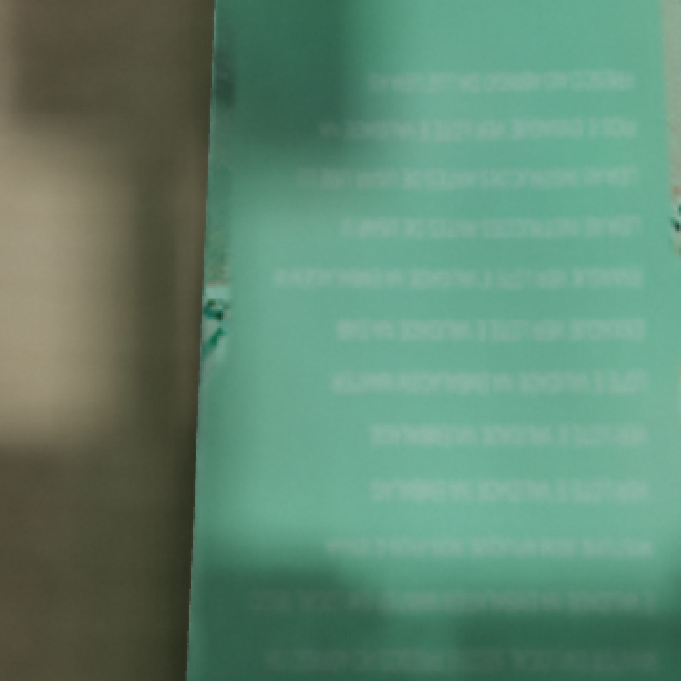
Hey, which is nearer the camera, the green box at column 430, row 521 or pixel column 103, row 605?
the green box at column 430, row 521

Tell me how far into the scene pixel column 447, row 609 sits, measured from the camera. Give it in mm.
about 92 mm

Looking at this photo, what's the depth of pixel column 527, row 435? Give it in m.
about 0.094 m

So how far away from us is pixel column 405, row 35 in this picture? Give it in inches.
about 4.0 in

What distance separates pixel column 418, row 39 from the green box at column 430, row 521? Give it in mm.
about 47 mm

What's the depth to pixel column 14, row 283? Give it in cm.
about 13.2 cm

